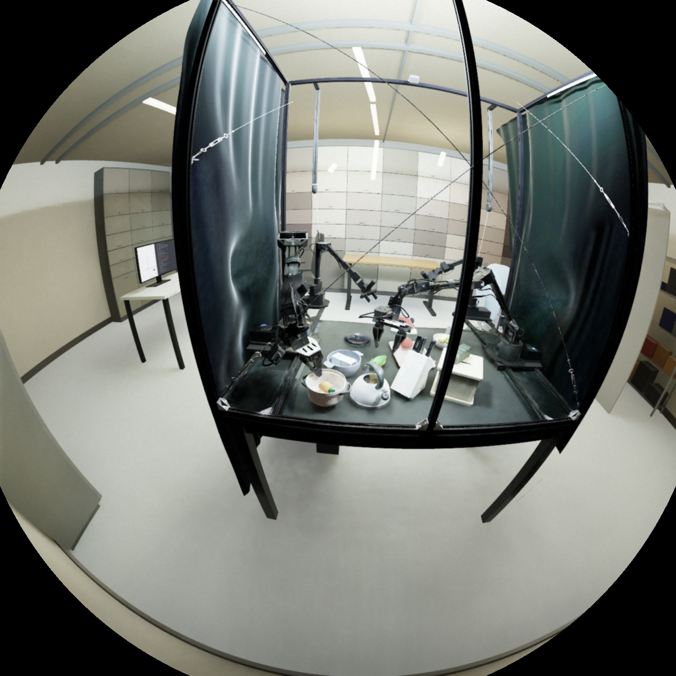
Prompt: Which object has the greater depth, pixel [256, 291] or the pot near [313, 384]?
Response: pixel [256, 291]

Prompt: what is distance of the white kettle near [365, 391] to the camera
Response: 717 millimetres

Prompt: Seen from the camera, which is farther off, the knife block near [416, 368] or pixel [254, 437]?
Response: pixel [254, 437]

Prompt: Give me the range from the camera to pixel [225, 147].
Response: 539 millimetres

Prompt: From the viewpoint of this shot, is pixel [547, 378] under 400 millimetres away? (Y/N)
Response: N

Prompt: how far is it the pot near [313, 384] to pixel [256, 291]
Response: 517 millimetres

